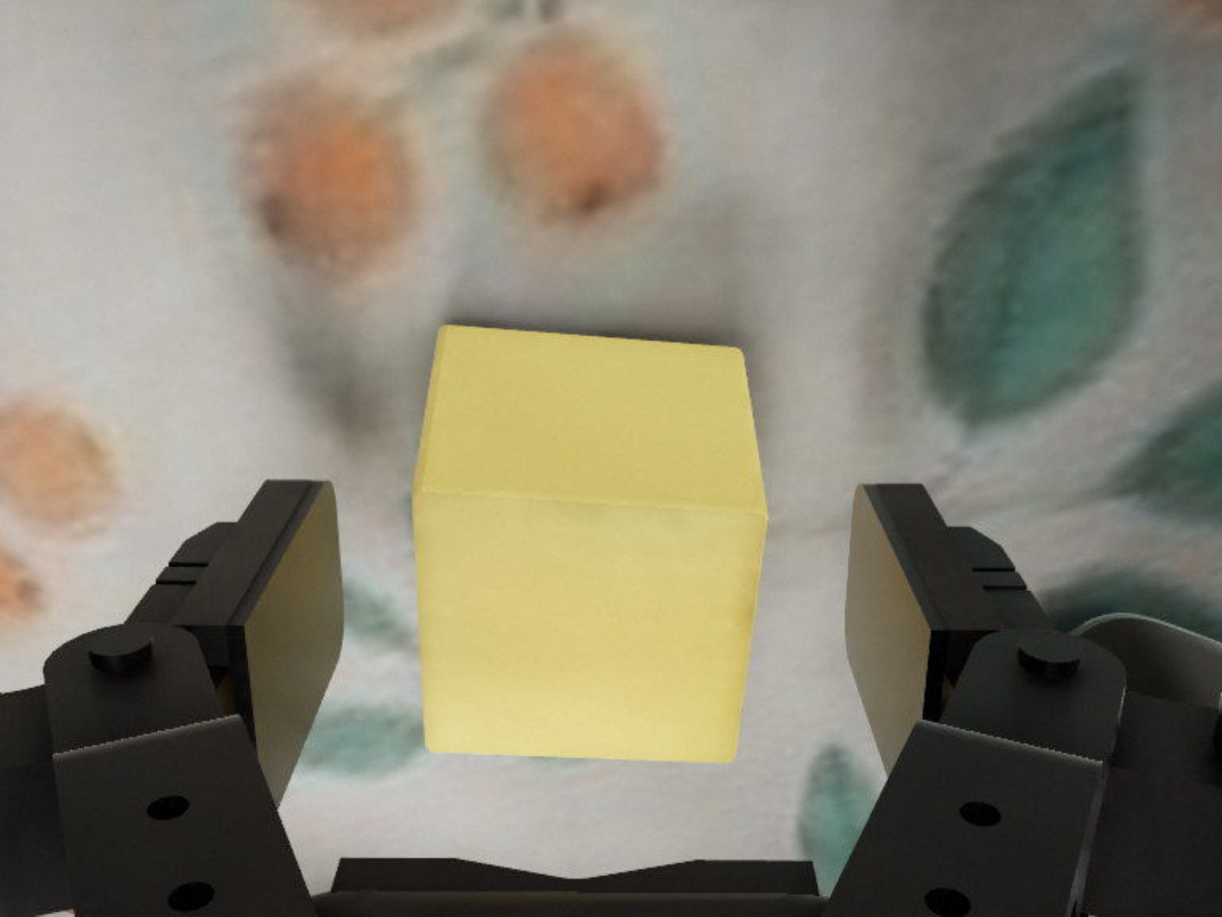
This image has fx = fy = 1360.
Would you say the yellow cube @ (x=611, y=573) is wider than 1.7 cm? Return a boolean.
True
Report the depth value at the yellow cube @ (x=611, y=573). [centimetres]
I'd estimate 13.7 cm.
